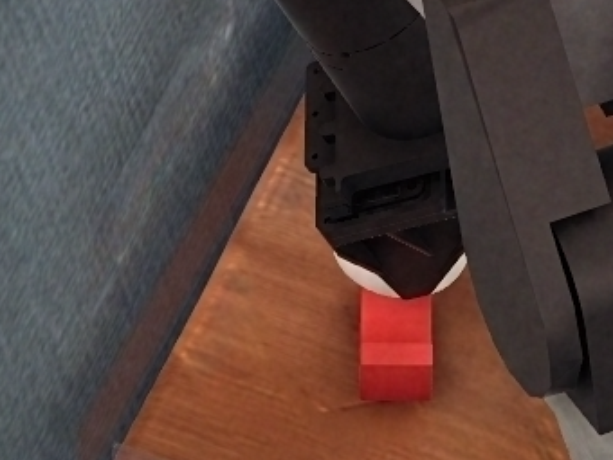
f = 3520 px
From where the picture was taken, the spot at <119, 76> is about 149 cm away.
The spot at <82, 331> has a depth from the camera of 149 cm.
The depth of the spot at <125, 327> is 153 cm.
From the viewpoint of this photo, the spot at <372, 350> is 140 cm away.
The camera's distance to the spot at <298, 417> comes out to 142 cm.
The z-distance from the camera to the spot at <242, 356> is 144 cm.
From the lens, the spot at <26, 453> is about 146 cm away.
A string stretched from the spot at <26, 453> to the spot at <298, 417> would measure 12 cm.
